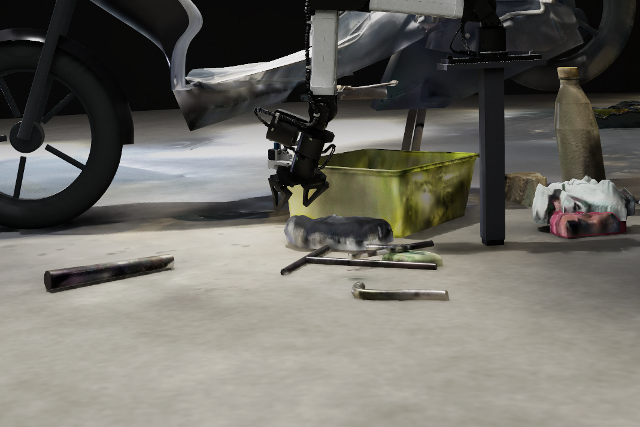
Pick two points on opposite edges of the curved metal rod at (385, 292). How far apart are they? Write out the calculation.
True size ≈ 16.9 cm
Endpoints: (351, 289), (447, 299)
Size in pixels = √((447 - 351)² + (299 - 289)²) = 97 px
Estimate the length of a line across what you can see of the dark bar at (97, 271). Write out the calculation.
True size ≈ 27.8 cm
Endpoints: (44, 281), (174, 259)
Size in pixels = √((174 - 44)² + (281 - 259)²) = 132 px
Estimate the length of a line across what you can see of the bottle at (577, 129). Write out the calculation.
True size ≈ 10.1 cm
Endpoints: (555, 133), (598, 127)
Size in pixels = √((598 - 555)² + (133 - 127)²) = 43 px
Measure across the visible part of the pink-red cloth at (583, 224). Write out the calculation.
True size ≈ 16.5 cm
Endpoints: (549, 223), (626, 226)
Size in pixels = √((626 - 549)² + (226 - 223)²) = 77 px
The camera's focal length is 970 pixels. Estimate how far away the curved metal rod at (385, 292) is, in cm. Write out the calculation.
Depth = focal length · true size / size in pixels = 970 · 16.9 / 97 = 169.0 cm
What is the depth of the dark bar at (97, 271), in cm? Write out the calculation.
Depth = focal length · true size / size in pixels = 970 · 27.8 / 132 = 204.3 cm
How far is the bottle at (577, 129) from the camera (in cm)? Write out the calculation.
Depth = focal length · true size / size in pixels = 970 · 10.1 / 43 = 227.8 cm
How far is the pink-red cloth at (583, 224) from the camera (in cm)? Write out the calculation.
Depth = focal length · true size / size in pixels = 970 · 16.5 / 77 = 207.9 cm
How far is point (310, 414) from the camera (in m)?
1.19
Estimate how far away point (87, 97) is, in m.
2.53
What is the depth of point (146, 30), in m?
2.45
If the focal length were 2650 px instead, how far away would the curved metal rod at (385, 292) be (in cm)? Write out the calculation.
Depth = focal length · true size / size in pixels = 2650 · 16.9 / 97 = 461.7 cm
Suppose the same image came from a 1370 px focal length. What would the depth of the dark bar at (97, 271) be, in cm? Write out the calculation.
Depth = focal length · true size / size in pixels = 1370 · 27.8 / 132 = 288.5 cm
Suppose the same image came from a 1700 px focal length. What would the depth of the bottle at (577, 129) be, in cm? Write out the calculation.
Depth = focal length · true size / size in pixels = 1700 · 10.1 / 43 = 399.3 cm
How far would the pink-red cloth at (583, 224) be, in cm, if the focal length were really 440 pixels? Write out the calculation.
Depth = focal length · true size / size in pixels = 440 · 16.5 / 77 = 94.3 cm
